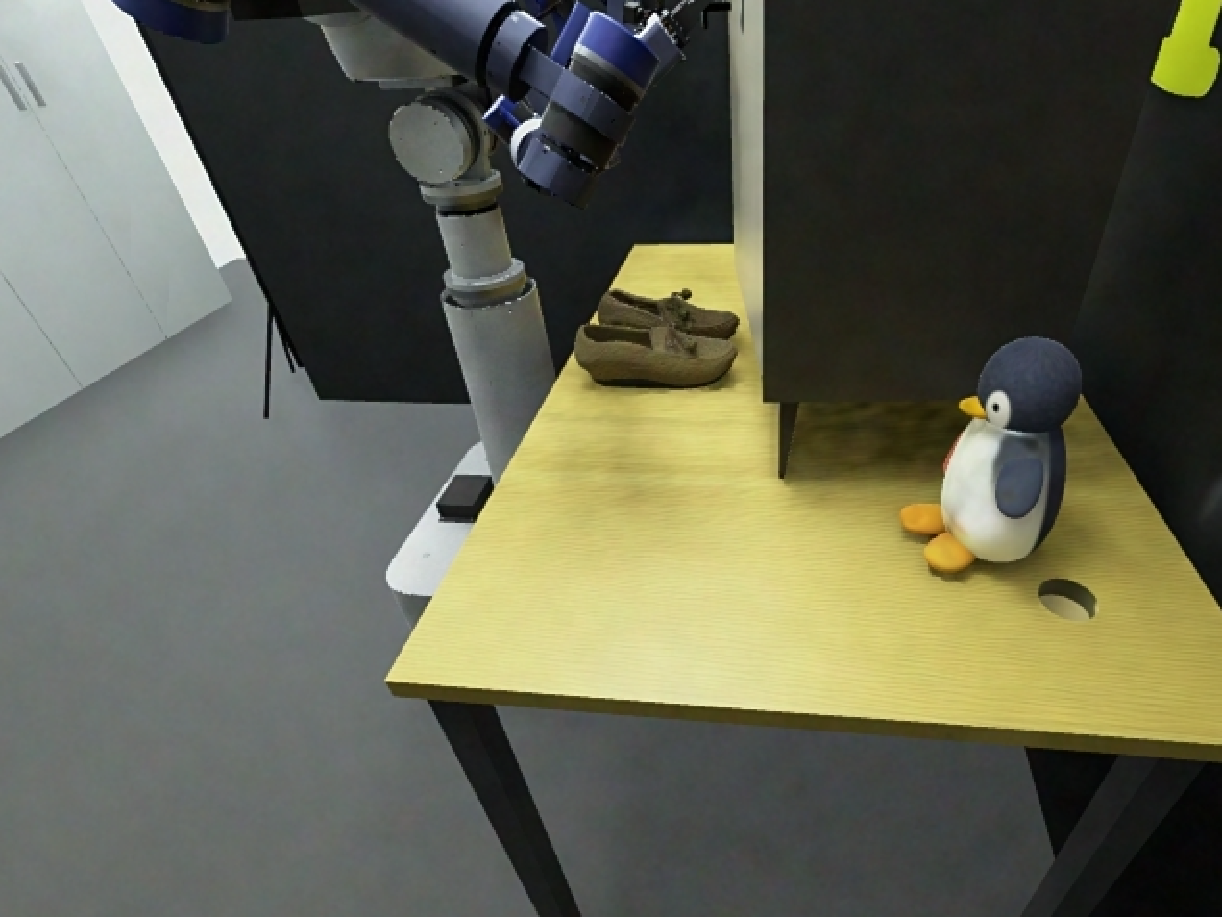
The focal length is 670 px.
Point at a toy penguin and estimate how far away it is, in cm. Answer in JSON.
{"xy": [996, 489], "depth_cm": 61.9}
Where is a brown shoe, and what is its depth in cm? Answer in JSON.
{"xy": [702, 366], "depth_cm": 99.1}
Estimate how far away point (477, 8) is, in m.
0.528
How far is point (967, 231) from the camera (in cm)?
62.8
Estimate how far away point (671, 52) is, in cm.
77.2
